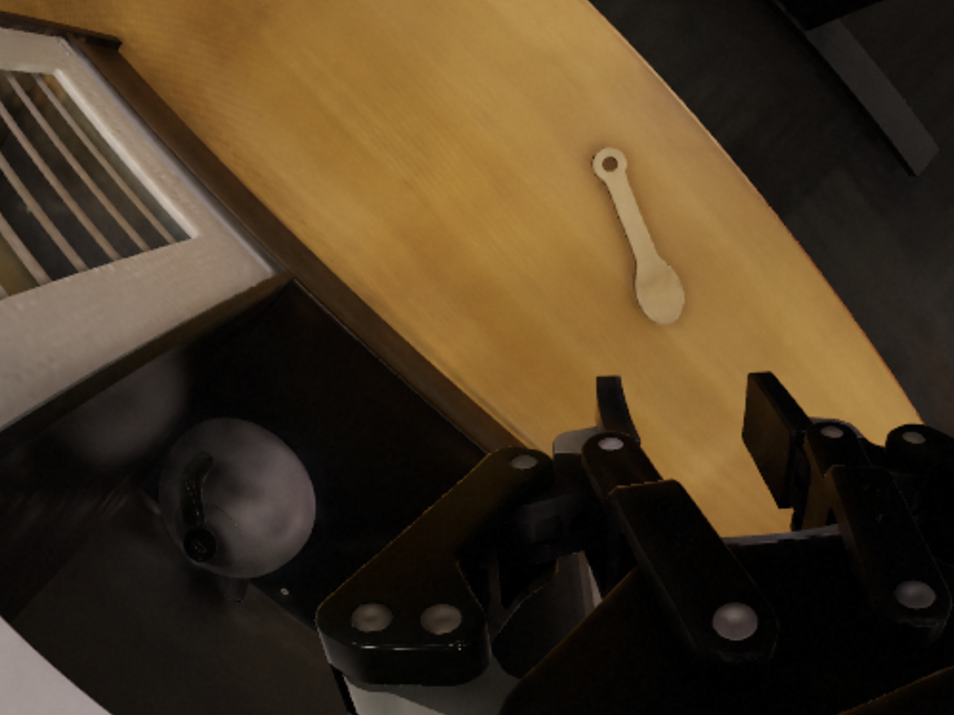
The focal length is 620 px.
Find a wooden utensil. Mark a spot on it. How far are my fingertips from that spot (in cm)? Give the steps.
Where the fingertips would meet: pixel (682, 405), depth ~ 16.8 cm
Wooden utensil: pixel (660, 285), depth ~ 50.9 cm
Ahead = object depth - fingertip depth = 50.9 - 16.8 = 34.1 cm
Right of the fingertips ~ 5.0 cm
Down from the fingertips ~ -4.7 cm
Distance = sqrt(ahead**2 + right**2 + down**2) = sqrt(34.1**2 + 5.0**2 + (-4.7)**2) = 34.8 cm
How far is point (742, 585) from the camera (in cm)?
7.2
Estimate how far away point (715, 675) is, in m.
0.062
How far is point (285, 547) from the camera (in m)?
0.396
